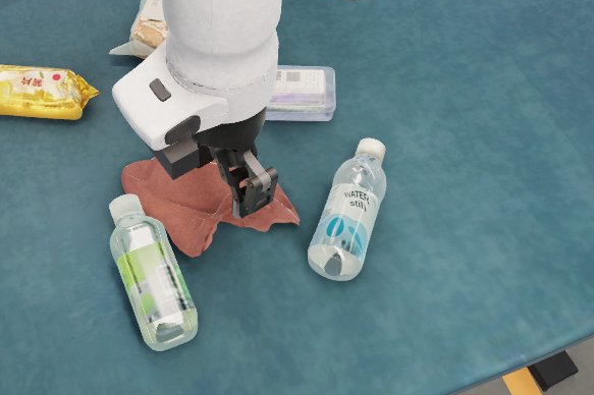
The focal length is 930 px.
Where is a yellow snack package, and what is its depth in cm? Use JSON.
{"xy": [28, 89], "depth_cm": 101.9}
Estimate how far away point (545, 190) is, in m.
1.021
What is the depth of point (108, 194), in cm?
98.6
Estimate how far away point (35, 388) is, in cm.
86.5
